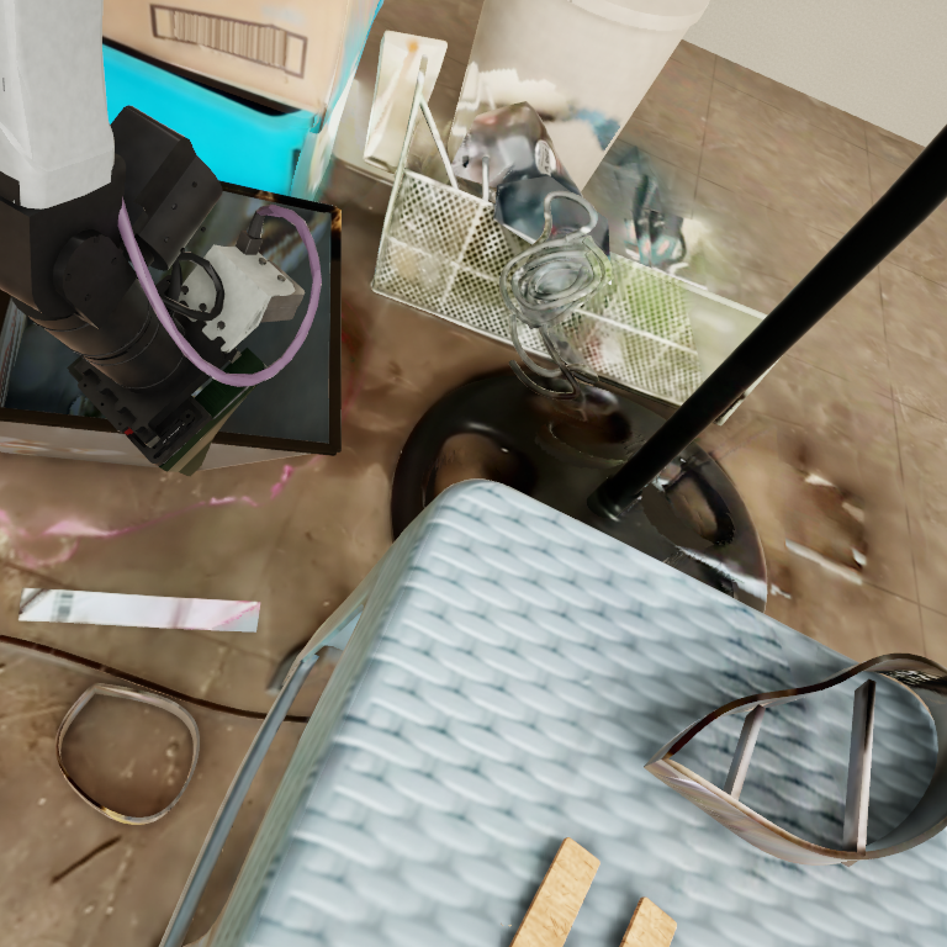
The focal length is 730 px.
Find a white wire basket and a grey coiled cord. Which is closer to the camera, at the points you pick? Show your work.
White wire basket: pixel (450, 269), depth ~ 100.1 cm
Grey coiled cord: pixel (541, 280), depth ~ 81.5 cm
Compare the depths: 81.5 < 100.1
Closer: grey coiled cord
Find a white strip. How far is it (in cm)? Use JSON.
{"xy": [217, 614], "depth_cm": 74.8}
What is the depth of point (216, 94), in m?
0.727
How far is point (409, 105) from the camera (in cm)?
100.5
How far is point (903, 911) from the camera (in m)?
0.299
